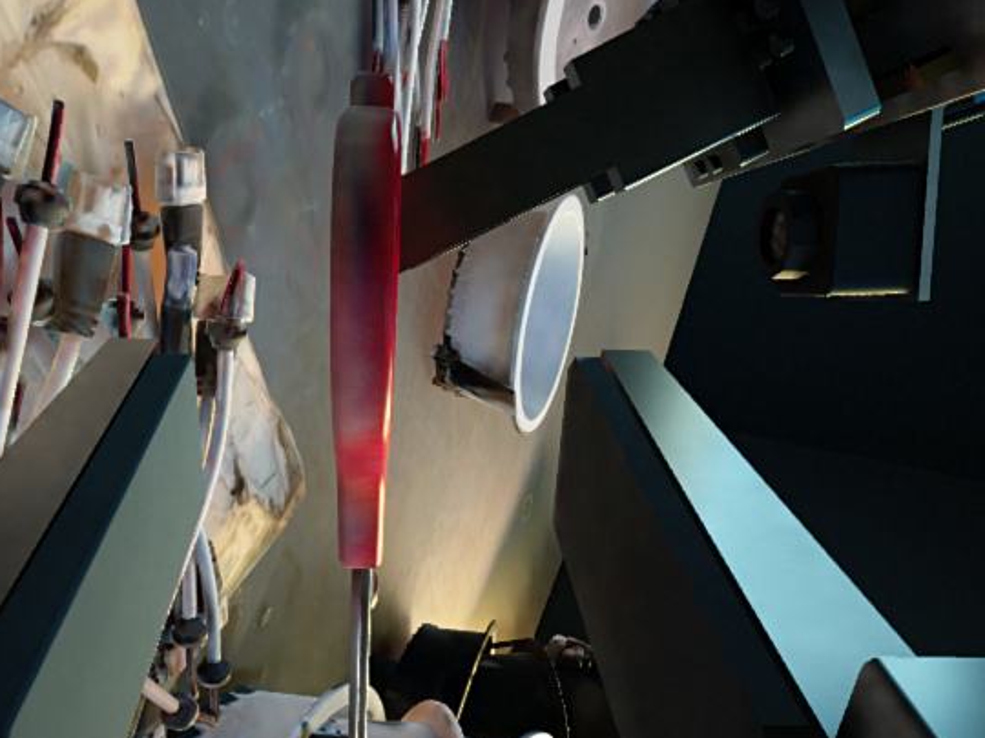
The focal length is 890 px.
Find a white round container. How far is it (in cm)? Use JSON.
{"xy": [520, 270], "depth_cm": 41.8}
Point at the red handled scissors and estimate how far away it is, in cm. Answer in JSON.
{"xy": [367, 330], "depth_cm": 9.7}
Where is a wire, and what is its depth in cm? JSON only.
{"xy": [44, 195], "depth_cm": 16.5}
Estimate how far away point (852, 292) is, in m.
0.167
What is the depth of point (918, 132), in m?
0.163
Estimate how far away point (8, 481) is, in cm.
5.2
